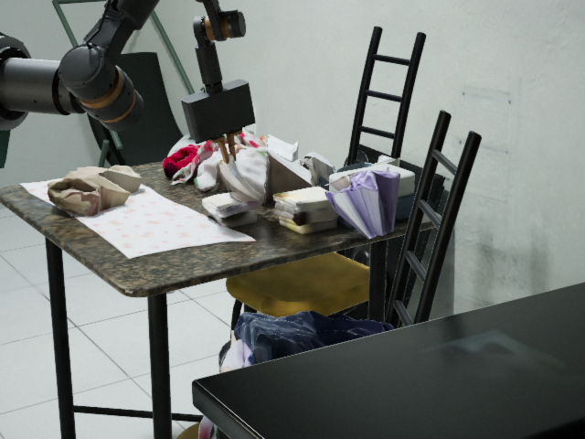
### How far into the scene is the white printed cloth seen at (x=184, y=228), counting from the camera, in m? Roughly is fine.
roughly 2.1 m

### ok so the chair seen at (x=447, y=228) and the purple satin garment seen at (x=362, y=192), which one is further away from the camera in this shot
the purple satin garment

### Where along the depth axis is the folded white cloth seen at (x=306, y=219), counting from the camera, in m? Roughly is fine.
roughly 2.1 m

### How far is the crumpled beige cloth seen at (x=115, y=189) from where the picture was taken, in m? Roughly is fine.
roughly 2.2 m

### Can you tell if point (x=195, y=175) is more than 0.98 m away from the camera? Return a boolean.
true

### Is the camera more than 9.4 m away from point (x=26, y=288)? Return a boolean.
false

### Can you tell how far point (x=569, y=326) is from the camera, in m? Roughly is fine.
roughly 1.3 m

